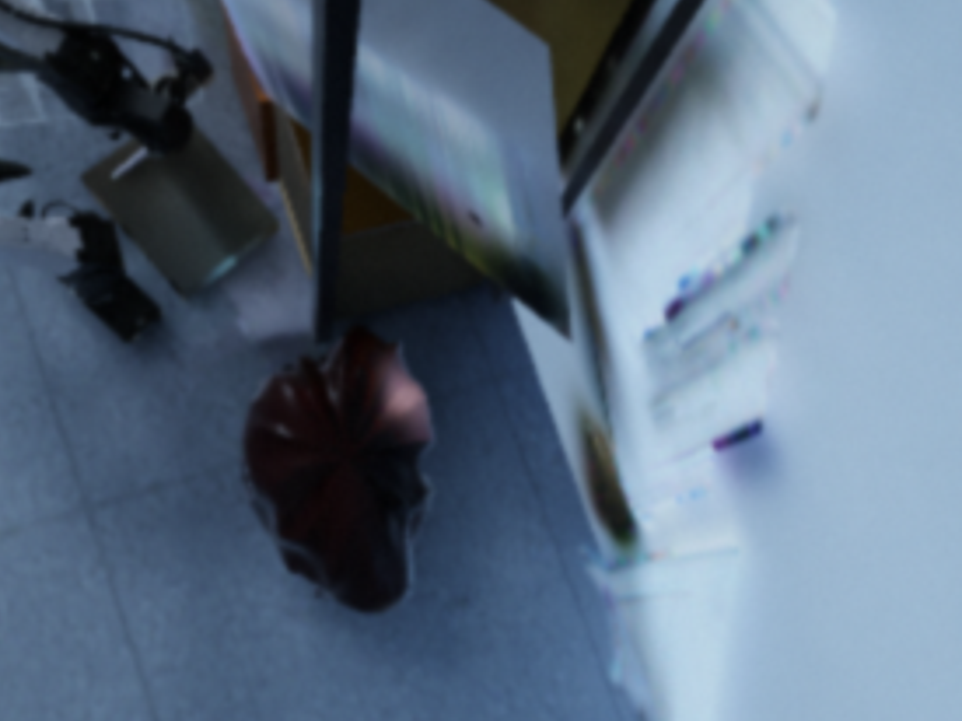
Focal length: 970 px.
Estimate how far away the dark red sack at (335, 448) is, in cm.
126.4
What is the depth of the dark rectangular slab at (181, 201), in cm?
141.6
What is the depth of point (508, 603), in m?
1.467
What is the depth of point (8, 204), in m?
1.380
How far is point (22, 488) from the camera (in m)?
1.312
